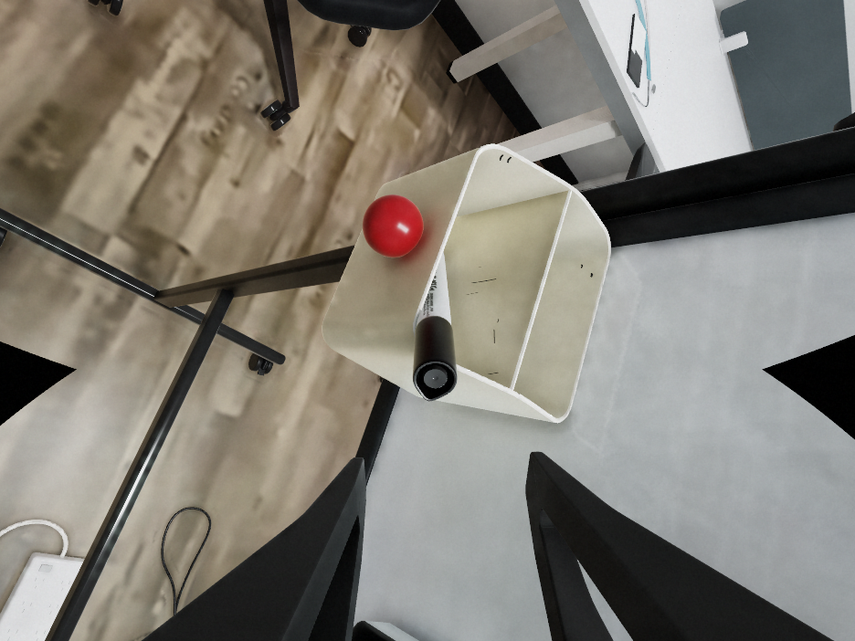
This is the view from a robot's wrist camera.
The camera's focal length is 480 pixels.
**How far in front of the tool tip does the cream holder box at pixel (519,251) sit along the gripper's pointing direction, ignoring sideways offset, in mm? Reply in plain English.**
159 mm forward.

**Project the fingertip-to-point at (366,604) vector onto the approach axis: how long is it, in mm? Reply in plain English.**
Something like 87 mm.

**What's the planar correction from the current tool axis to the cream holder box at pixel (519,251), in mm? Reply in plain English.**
Shift it 48 mm to the right and 13 mm up.

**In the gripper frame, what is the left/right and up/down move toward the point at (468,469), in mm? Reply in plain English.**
The alignment correction needed for the point at (468,469) in the gripper's own frame is 22 mm to the right and 110 mm down.

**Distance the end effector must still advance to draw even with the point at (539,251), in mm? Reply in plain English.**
149 mm along the approach axis.

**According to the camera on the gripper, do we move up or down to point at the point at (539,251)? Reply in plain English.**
Up from the camera's view.

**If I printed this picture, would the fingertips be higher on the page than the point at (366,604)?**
Yes.

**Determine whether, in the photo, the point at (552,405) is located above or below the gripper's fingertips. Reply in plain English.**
The point at (552,405) appears above the gripper's fingertips in the photo.

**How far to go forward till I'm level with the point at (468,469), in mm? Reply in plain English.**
Roughly 122 mm ahead of the tips.

